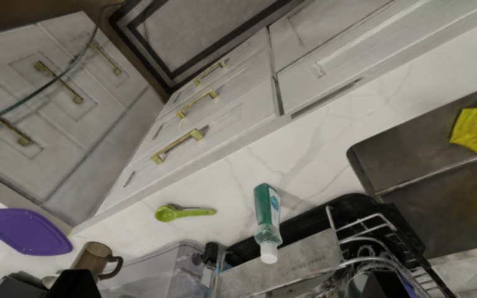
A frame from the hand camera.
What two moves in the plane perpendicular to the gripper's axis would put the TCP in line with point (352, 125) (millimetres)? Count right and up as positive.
167, -58
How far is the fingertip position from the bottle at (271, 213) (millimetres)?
313
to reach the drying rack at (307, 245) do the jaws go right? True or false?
true
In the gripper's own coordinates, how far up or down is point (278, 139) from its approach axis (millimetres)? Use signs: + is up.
-87
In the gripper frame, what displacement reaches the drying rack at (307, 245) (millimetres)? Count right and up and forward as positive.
114, -245, 220
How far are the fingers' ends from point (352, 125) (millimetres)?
323
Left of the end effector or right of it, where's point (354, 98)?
right
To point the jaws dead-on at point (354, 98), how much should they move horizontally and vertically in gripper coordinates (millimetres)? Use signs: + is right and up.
159, -17
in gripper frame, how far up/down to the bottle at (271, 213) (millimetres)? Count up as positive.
-194
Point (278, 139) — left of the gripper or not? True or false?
false
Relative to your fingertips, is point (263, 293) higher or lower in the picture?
lower
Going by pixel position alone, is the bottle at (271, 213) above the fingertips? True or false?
true
